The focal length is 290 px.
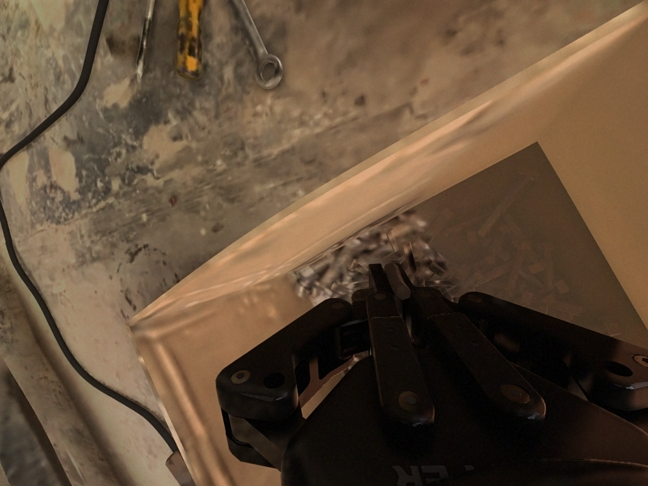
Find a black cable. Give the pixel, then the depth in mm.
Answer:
[124,400], 379 mm

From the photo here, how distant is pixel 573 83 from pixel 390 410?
0.313 ft

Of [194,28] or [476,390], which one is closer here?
[476,390]

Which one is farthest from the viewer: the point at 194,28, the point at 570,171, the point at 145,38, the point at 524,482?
the point at 145,38

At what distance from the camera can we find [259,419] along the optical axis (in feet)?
0.258

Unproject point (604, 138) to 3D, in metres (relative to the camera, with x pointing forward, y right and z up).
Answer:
(0.094, 0.090, 0.034)

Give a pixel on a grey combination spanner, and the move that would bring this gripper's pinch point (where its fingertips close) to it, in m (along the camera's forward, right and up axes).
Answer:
(243,12), offset (0.063, -0.099, 0.205)

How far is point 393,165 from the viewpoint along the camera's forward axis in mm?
81

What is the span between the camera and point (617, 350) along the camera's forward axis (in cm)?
8.5

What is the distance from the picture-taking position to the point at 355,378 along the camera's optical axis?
0.276 ft

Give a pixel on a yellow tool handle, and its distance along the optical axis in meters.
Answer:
(190, 56), 0.250 meters

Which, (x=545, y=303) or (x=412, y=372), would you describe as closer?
(x=412, y=372)

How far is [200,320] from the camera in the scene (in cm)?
14.4

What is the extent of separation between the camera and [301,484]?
0.059 meters

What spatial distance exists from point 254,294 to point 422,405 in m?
0.131

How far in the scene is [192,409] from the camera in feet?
0.391

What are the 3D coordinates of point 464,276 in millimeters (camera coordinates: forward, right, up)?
(168, 81, -19)

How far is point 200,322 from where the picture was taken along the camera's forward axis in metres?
0.143

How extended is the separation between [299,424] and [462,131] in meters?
0.089

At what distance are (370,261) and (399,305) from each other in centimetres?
5.9
